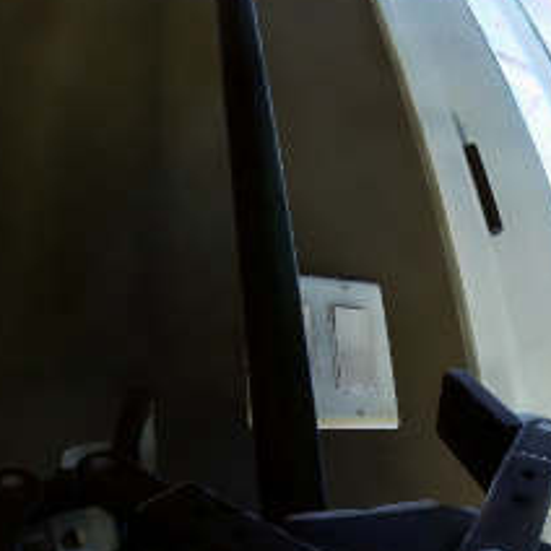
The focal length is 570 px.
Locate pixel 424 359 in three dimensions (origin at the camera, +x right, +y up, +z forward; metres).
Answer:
(0.116, -0.063, 0.424)

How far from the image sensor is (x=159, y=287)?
1.240 ft

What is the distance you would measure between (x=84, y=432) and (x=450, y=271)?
1.059 ft

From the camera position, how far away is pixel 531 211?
559 millimetres

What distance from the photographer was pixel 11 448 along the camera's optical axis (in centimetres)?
29.6

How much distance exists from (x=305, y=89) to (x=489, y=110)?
24.5cm

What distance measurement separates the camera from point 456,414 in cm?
15.2

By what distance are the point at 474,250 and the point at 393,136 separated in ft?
0.453

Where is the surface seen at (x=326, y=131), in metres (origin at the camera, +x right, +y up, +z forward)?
(0.047, 0.132, 0.505)

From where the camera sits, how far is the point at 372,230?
466mm

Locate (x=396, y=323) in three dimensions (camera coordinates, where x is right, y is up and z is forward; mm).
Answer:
(94, -36, 430)

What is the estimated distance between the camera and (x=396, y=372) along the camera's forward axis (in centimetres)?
40.9

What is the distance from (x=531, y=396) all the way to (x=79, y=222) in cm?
38.9

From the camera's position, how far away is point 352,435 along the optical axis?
1.227 ft

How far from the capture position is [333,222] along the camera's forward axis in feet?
1.496

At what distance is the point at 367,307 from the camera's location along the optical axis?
0.420m
